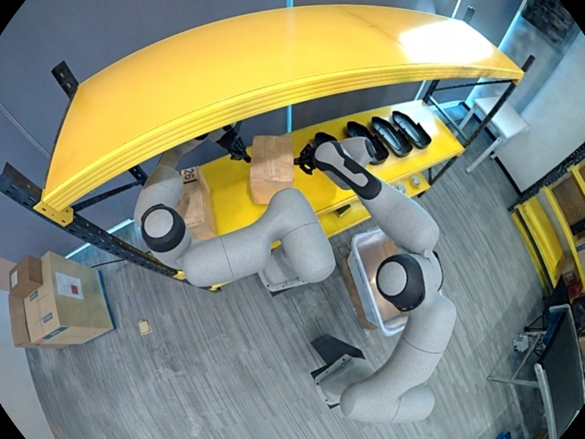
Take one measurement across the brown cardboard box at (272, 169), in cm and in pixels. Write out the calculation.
Actual size ≈ 16.6 cm
Edges: (250, 169), (293, 169)
Apparent size = 293 - 250 = 43 px
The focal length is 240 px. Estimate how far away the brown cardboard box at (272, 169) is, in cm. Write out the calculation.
Depth = focal length × actual size / apparent size = 240 × 16.6 / 43 = 92.7 cm
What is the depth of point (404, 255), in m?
0.435
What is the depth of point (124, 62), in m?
0.476
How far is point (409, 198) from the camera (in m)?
0.518
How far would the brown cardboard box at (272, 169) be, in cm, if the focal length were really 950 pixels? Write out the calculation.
Depth = focal length × actual size / apparent size = 950 × 16.6 / 43 = 366.7 cm
